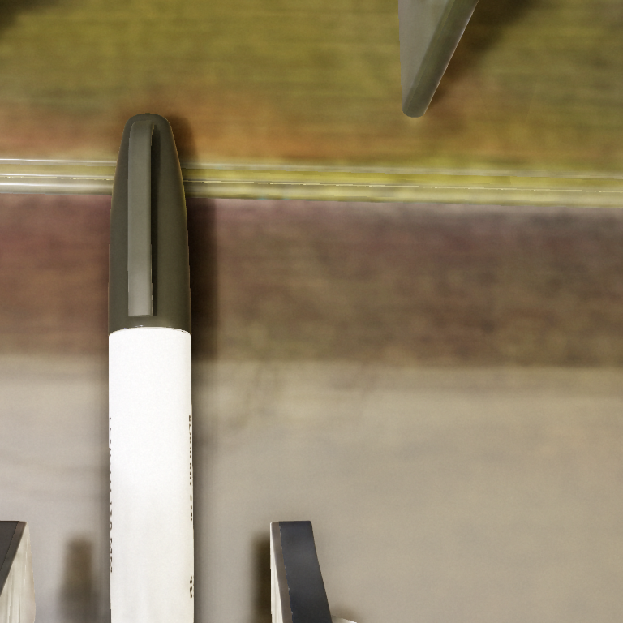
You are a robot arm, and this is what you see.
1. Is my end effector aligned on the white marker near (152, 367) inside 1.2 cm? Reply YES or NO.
NO
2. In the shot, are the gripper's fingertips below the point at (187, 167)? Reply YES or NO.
YES
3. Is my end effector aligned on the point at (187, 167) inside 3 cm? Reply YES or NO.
NO
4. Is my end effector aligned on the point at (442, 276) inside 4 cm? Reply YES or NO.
NO
